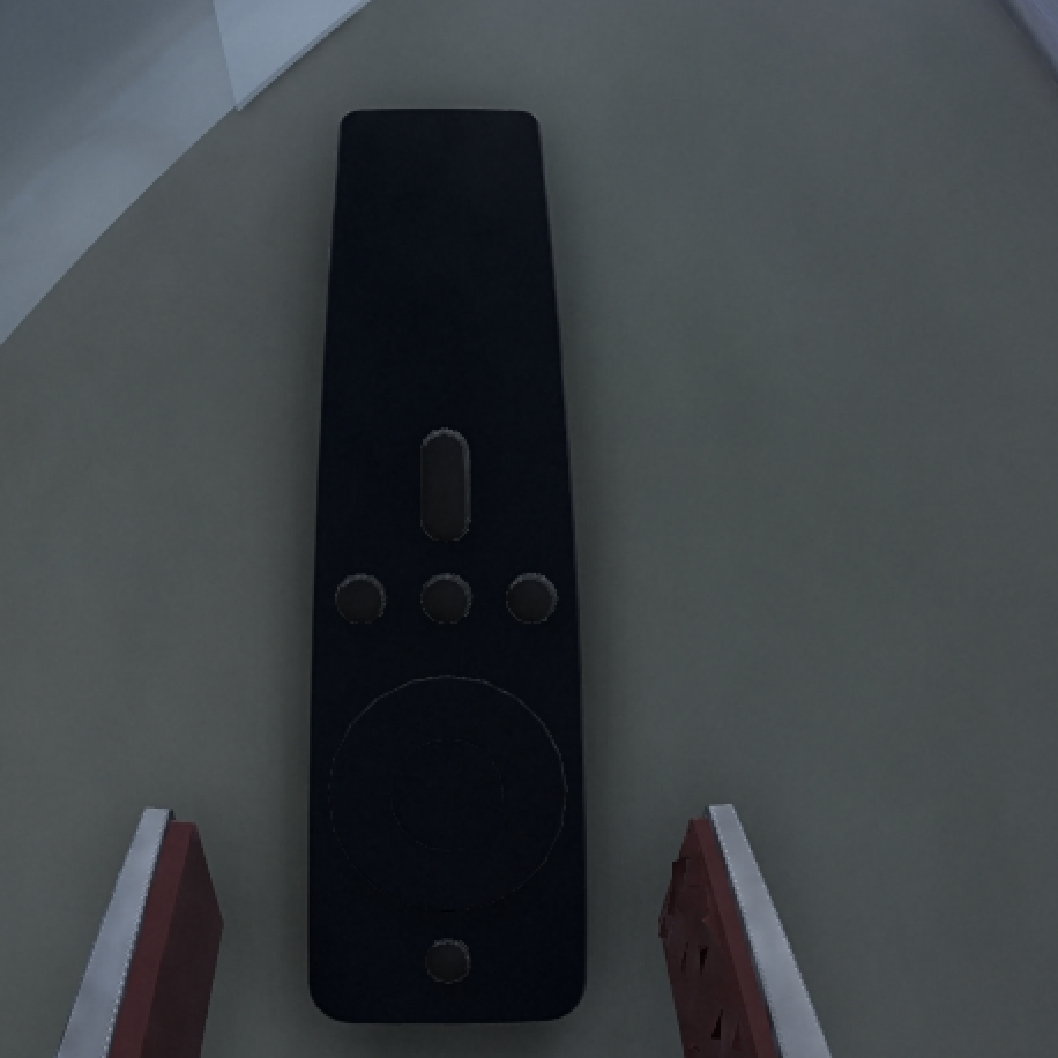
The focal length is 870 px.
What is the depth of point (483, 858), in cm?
10.7
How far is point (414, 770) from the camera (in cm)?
11.0
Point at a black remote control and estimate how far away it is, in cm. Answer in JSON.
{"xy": [490, 885], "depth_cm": 10.6}
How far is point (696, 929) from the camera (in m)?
0.090
